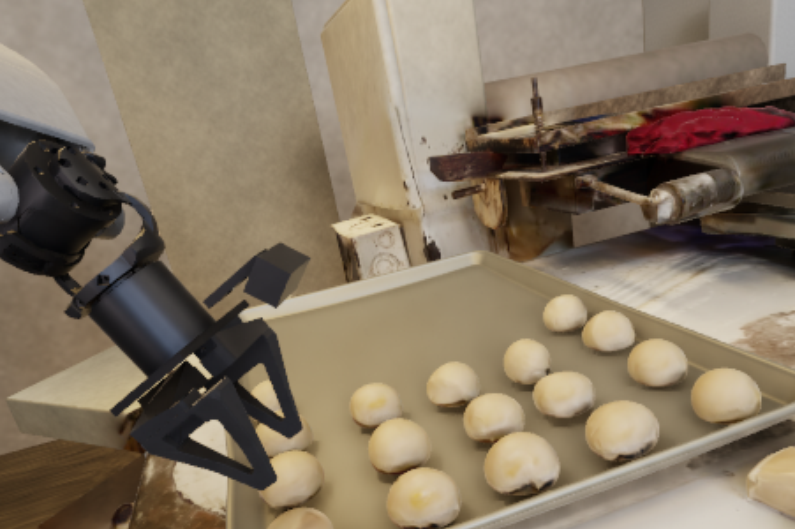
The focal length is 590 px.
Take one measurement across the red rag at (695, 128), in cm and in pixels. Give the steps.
True size ~ 24.1 cm
Edge pixels: (626, 143), (784, 109)
Size in the image = sqrt((784 - 626)**2 + (143 - 109)**2) = 162 px
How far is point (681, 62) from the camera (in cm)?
112.2
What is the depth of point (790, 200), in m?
0.702
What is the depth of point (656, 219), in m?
0.695
